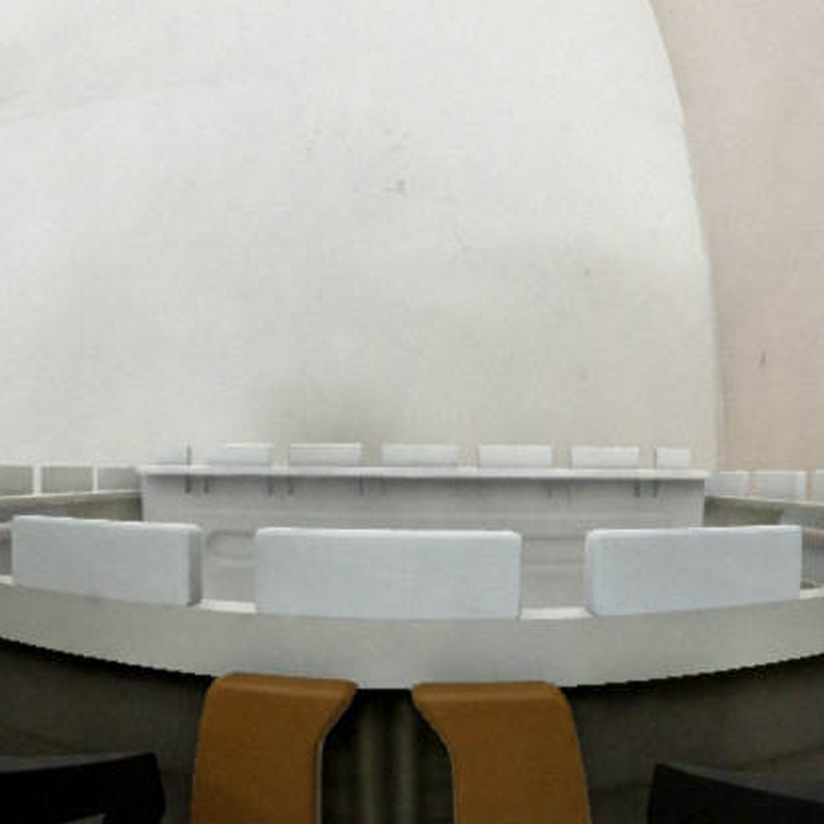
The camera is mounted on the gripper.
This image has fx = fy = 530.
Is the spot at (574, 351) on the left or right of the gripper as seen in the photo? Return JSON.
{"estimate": "right"}
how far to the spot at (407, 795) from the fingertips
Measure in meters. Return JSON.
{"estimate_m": 0.018}
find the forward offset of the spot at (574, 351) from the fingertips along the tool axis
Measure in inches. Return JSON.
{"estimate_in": 15.1}
